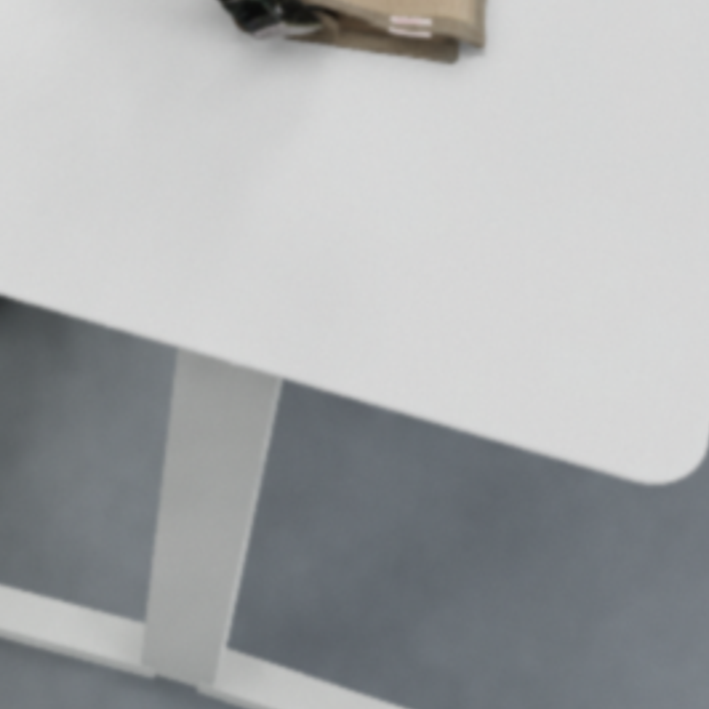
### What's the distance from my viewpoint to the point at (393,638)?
around 2.00 m

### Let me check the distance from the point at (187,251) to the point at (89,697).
around 0.78 m

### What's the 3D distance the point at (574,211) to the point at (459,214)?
around 0.07 m

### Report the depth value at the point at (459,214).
around 1.30 m

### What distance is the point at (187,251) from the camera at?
around 1.25 m

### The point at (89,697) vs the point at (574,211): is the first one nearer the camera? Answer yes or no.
no

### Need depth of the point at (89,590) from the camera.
around 1.97 m

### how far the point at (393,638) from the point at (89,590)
around 0.30 m

